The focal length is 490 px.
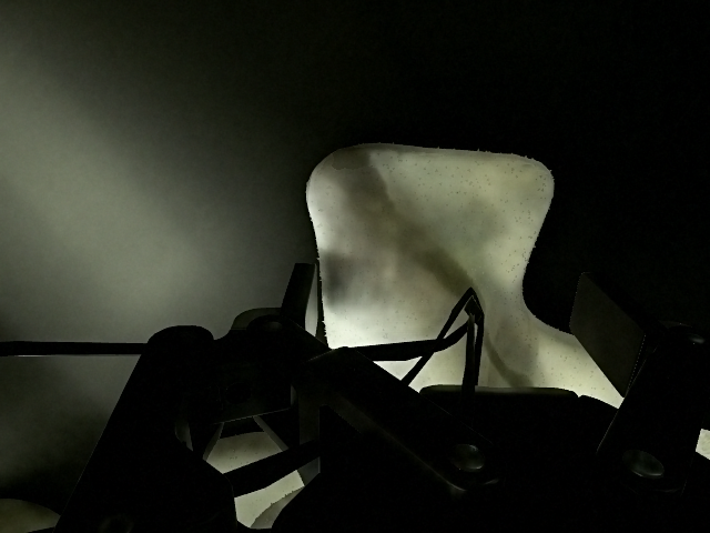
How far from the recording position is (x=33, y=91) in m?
0.159

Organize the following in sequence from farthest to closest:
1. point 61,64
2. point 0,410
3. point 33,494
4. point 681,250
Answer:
point 33,494 → point 0,410 → point 681,250 → point 61,64

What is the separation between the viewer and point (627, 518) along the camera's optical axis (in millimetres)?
72

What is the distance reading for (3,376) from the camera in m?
0.208

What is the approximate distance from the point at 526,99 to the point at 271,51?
0.276 feet

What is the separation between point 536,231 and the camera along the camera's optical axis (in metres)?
0.167

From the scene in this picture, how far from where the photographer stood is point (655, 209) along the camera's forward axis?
6.99 inches

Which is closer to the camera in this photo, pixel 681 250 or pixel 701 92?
pixel 701 92

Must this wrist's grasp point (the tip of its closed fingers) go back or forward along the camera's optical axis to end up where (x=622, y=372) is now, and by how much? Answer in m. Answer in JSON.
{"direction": "back", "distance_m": 0.041}

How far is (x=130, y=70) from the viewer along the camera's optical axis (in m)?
0.156

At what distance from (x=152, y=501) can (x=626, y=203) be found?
17.6 centimetres

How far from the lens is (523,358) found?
0.573 ft

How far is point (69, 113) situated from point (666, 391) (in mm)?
183

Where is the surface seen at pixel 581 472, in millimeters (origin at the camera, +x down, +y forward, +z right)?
(34, 80, 37)

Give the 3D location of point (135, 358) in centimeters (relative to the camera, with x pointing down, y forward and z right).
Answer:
(3.8, 20.4, -9.2)

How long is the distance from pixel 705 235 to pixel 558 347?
6.9cm

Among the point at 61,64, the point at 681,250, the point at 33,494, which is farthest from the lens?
the point at 33,494

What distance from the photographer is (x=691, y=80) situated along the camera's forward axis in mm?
159

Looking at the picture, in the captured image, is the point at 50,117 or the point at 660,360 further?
the point at 50,117

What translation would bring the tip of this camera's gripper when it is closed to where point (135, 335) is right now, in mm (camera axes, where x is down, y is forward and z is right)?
(24, 27, -120)

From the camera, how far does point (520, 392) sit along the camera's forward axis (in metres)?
0.100

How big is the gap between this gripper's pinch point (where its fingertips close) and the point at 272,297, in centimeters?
6.6

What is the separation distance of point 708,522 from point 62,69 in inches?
7.70

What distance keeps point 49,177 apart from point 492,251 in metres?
0.155

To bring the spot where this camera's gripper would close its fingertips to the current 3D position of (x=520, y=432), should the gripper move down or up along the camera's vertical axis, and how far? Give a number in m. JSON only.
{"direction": "down", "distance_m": 0.026}

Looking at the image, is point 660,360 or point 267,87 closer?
point 660,360

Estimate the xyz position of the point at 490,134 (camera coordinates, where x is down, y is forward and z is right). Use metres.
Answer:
(-0.045, 0.166, 0.046)
